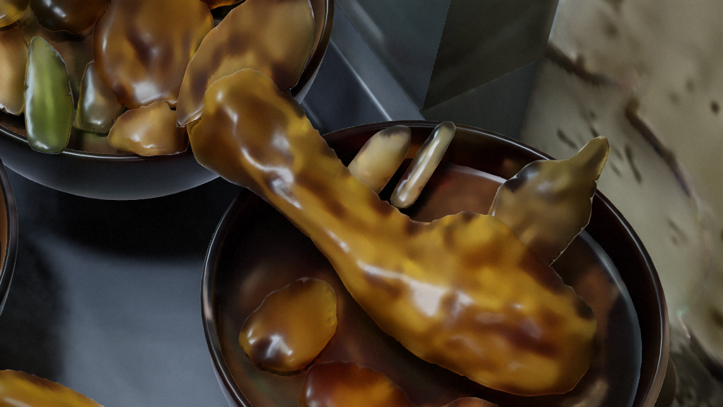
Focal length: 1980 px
Q: Need depth of the chicken drumstick located at column 433, row 282 from the camera. Answer in m. Roughly is fine.
A: 0.45 meters
Q: How far is the spot at pixel column 321, row 279 from me, looking through this camera, in m? Roughly is fine.
A: 0.47 meters
Q: distance from camera to the spot at pixel column 613, row 182, in m? Roughly is fine.
A: 0.58 meters
Q: Please tell me the depth of the spot at pixel column 312, row 236 as seen from the camera. Answer in m. Roughly is fine.
A: 0.46 meters
Q: distance camera the spot at pixel column 466, row 389
Answer in m. Roughly is fine.
A: 0.46 meters
Q: Estimate depth: the spot at pixel column 128, row 351. Answer in m. Roughly is fine.
A: 0.51 meters
Q: Tell me the distance from the viewpoint to the spot at pixel column 445, row 193. Answer in m. Roughly is fine.
A: 0.49 meters
